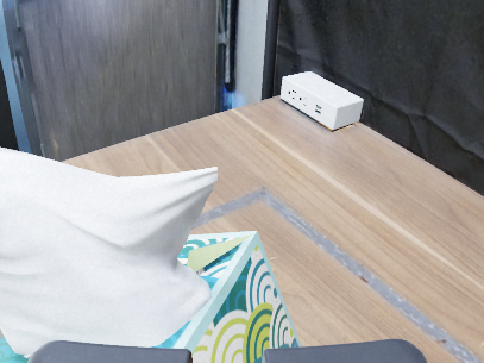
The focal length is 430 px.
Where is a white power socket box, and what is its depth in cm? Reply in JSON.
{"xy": [316, 92], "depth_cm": 72.9}
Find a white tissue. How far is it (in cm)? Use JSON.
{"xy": [63, 274], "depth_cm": 12.2}
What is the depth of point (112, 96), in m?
1.91
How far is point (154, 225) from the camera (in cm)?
12.9
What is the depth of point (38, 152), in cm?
178.0
